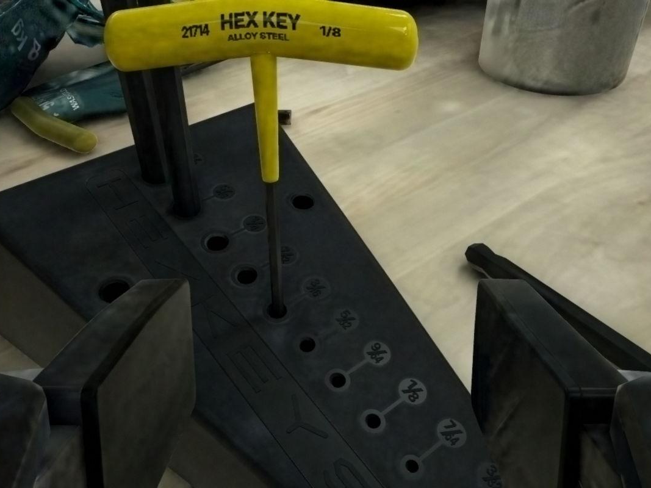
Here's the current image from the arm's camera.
How far into the scene is the yellow handle located at [48, 129], counting from the camera? Give it in centimeters.
33.8 cm

How far into the scene is point [243, 72], counting from the camera? Give it in centimeters.
42.1 cm

How far into the scene is point [568, 14], counting from the camera? Give it in centimeters.
35.1 cm

How far into the scene is point [272, 193], counting from the camera? Give it in centimeters.
17.4 cm

How far into the scene is point [252, 419], counting from the camera? Give it in centimeters.
17.0 cm

How far into the scene is point [243, 277], counting from the camera? Give it in centimeters.
21.0 cm

